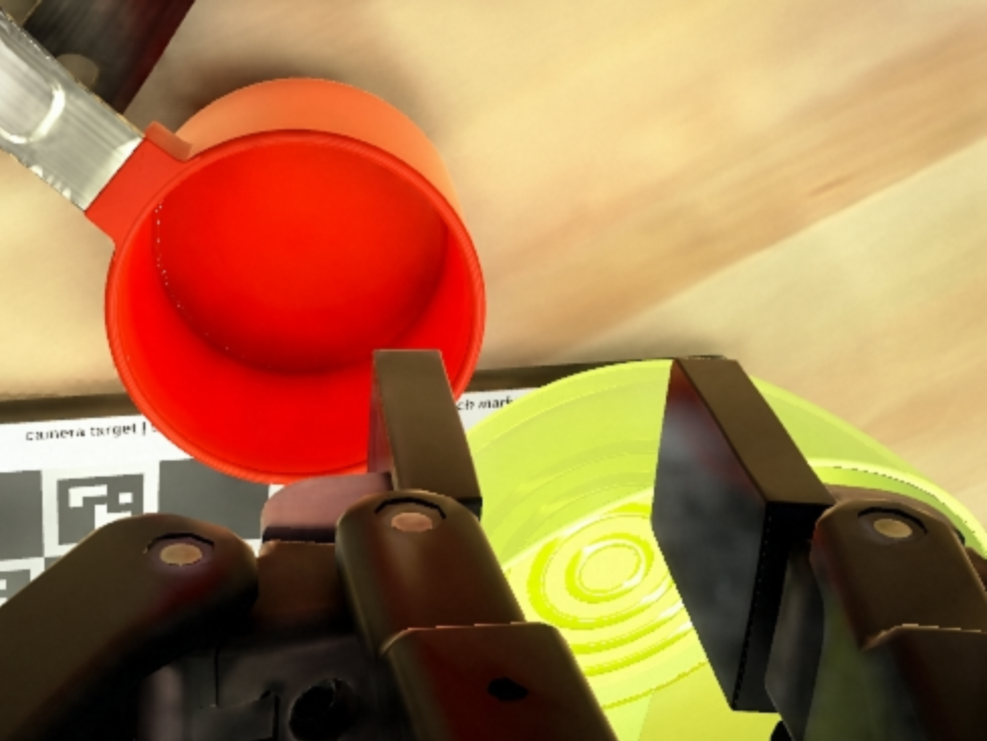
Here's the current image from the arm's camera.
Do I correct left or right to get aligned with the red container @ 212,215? left
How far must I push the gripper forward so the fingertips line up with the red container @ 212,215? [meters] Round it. 0.08 meters
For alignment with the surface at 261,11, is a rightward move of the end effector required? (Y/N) N
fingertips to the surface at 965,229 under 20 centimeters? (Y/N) Y
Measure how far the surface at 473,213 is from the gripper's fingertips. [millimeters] 94 millimeters
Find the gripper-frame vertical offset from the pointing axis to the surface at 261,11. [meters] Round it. 0.03 meters up
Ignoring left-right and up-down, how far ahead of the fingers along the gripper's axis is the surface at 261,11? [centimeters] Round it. 8 centimeters
